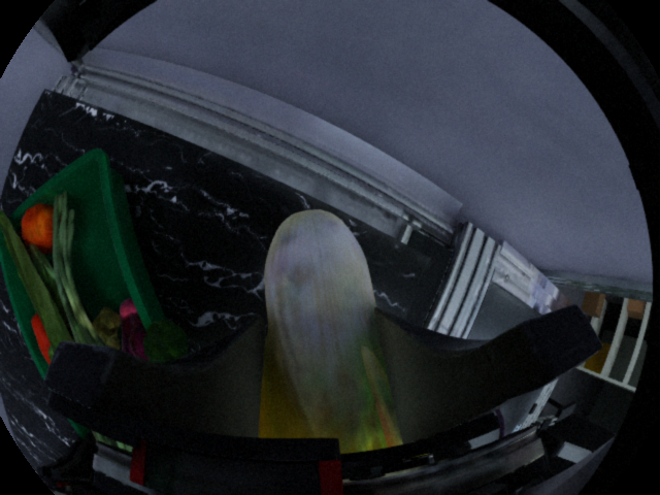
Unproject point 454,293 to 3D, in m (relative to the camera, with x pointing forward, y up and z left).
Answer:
(0.338, -0.067, -0.181)

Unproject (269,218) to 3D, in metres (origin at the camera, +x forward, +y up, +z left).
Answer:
(0.277, 0.033, 0.067)

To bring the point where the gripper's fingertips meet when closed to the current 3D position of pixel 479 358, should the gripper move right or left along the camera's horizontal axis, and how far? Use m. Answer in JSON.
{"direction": "right", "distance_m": 0.040}

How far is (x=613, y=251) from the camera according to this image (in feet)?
0.639

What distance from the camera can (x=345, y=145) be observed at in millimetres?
318

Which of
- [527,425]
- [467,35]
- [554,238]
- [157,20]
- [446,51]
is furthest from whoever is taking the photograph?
[527,425]

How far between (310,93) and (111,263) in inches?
12.26

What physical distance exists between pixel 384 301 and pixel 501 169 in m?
0.212

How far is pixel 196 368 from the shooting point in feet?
0.203

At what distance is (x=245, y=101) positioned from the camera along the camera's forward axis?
28.5cm

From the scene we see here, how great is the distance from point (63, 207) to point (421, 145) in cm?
42.7

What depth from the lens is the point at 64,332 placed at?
0.156m

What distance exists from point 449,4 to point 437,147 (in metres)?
0.174

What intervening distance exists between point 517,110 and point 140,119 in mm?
434

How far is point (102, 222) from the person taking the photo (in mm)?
225

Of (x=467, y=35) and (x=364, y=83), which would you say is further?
(x=364, y=83)

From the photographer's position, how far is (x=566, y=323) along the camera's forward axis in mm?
33

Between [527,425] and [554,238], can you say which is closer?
[554,238]

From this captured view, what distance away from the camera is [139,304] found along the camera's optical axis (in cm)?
18.8

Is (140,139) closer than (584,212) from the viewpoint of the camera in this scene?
No

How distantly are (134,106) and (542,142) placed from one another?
0.489 metres

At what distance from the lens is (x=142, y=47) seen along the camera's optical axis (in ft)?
0.694

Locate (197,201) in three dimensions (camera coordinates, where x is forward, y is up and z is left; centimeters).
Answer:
(25.7, 5.2, 14.9)

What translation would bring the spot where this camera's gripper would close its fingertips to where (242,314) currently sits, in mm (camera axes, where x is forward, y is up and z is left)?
(134, -41, 95)

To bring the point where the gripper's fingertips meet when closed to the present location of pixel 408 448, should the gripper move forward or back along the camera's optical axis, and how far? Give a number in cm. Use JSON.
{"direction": "back", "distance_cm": 8.3}

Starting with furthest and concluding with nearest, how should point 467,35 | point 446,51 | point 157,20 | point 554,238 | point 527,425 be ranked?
point 527,425 → point 554,238 → point 157,20 → point 446,51 → point 467,35

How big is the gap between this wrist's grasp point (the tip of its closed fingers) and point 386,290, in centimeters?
19.0
